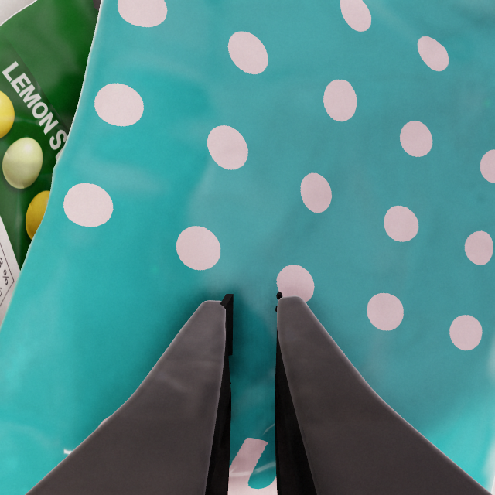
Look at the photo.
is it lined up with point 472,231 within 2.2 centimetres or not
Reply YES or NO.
NO
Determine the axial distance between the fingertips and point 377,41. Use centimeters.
approx. 5.1 centimetres
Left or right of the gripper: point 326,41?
right
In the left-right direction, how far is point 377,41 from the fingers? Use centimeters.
2.8 centimetres right
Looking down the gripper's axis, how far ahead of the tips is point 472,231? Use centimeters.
approx. 3.2 centimetres
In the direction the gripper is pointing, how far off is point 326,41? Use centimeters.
approx. 4.6 centimetres
